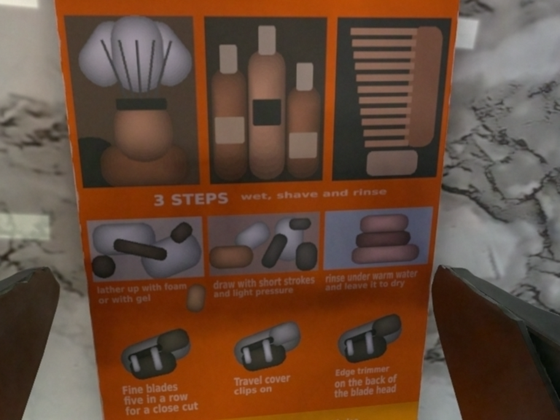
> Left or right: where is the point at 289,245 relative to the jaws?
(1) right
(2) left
1
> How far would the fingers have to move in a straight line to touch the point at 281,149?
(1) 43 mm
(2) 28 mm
2
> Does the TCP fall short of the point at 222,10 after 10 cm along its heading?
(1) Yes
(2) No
2
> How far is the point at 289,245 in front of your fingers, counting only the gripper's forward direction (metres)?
0.010 m
